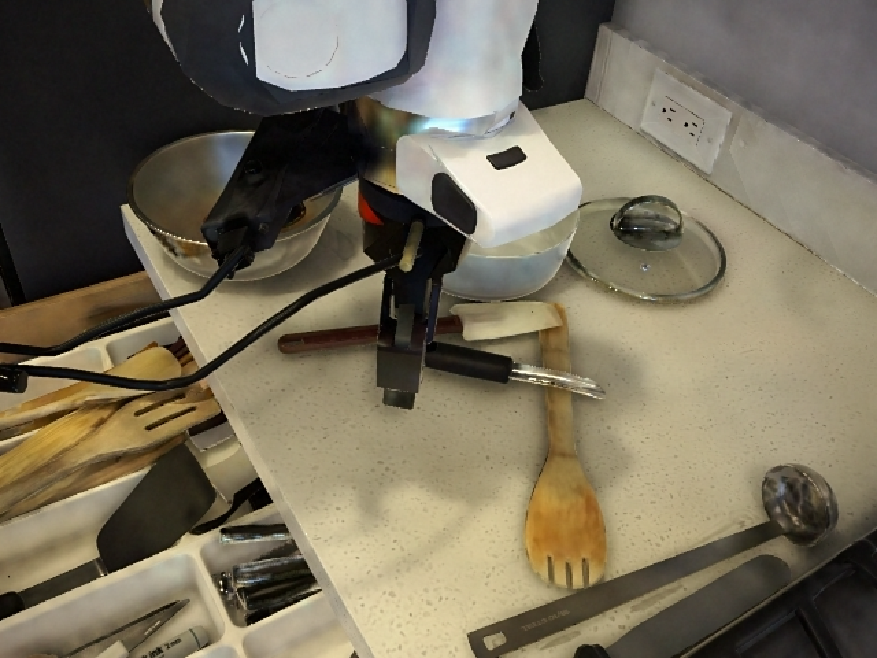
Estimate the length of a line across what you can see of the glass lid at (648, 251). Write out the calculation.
Real size: about 11.1 cm
Opposite edges: (635, 300), (663, 197)
Apparent size = sqrt((663 - 635)^2 + (300 - 197)^2) = 107 px
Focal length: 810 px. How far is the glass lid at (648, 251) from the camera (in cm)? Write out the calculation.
Depth = focal length * real size / apparent size = 810 * 11.1 / 107 = 84.0 cm
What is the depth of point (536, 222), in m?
0.393
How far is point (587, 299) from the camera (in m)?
0.797
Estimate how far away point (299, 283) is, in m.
0.781
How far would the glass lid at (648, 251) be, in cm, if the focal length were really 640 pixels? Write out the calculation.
Depth = focal length * real size / apparent size = 640 * 11.1 / 107 = 66.4 cm
